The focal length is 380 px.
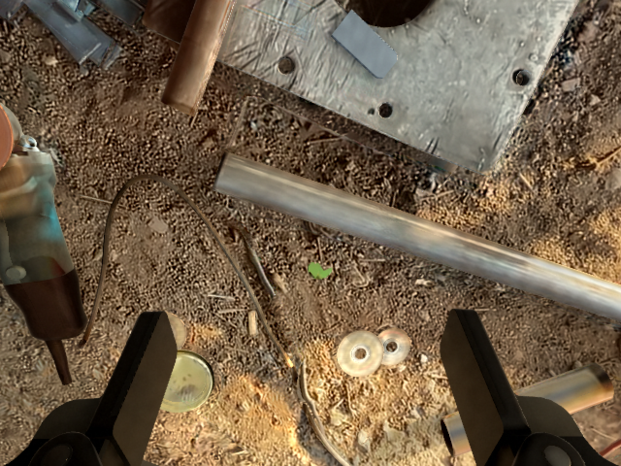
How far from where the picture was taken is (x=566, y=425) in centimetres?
8.7

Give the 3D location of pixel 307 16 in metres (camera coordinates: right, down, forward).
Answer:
(-0.003, -0.204, 0.357)

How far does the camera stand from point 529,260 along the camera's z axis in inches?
17.97

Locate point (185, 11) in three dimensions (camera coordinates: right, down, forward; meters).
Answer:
(-0.115, -0.205, 0.350)

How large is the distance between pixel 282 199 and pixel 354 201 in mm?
80

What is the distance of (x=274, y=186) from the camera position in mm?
405

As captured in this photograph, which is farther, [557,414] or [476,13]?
[476,13]

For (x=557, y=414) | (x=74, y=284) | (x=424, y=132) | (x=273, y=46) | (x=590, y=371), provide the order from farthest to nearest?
(x=590, y=371) > (x=74, y=284) > (x=424, y=132) > (x=273, y=46) > (x=557, y=414)

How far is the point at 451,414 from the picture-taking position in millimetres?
525

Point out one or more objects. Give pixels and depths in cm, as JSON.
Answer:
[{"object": "hammer", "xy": [194, 74], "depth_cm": 34.1}, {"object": "brown grinder cord", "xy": [256, 304], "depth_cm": 45.5}, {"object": "long silver steel pipe", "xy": [379, 223], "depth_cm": 42.4}]

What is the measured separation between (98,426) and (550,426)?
0.336 feet

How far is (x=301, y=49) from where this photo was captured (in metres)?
0.363

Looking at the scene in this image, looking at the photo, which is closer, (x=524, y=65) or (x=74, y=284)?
(x=524, y=65)

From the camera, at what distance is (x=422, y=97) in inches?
14.88

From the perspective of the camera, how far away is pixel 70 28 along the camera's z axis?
40.0cm

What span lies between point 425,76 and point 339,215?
0.163 metres

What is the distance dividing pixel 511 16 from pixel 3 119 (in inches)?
19.20

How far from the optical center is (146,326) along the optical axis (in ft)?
0.355
